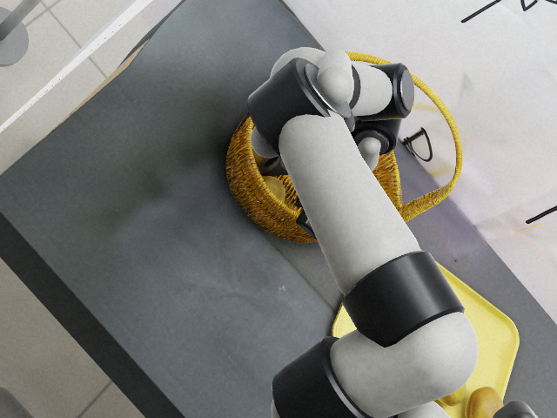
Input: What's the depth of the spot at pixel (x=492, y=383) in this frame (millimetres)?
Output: 1798mm
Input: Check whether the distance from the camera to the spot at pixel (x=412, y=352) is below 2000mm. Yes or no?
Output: Yes
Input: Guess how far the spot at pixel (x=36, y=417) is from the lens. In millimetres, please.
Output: 2187mm
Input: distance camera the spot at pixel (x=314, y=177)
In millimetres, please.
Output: 1089mm
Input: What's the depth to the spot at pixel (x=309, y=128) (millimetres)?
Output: 1113mm
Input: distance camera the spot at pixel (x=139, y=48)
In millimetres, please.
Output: 1625mm
